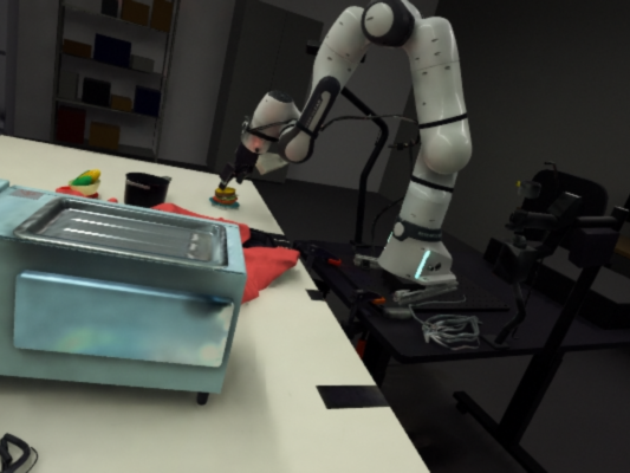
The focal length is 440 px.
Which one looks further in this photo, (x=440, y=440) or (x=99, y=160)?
(x=440, y=440)

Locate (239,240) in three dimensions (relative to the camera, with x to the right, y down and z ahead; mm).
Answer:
(-106, 6, 609)

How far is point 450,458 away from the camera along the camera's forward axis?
1.780 m

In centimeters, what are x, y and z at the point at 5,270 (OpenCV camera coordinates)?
(-32.9, 3.6, 45.4)

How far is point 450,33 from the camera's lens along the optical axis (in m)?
1.017

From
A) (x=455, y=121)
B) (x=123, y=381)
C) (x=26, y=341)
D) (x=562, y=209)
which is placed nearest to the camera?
(x=26, y=341)

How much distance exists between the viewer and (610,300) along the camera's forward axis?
130.9 centimetres

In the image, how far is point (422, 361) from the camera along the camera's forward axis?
93.0 centimetres

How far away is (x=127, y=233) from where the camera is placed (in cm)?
55.0

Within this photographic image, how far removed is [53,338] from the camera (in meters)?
0.479

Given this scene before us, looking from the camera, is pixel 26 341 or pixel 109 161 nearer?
pixel 26 341

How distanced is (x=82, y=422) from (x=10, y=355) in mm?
113

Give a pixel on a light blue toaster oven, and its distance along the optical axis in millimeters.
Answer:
(175, 331), 508 millimeters

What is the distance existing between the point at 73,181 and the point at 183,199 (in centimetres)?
32.8

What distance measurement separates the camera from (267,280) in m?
0.957

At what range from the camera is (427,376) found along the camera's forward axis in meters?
2.293

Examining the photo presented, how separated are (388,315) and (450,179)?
390 mm

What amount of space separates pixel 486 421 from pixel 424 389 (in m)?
0.321
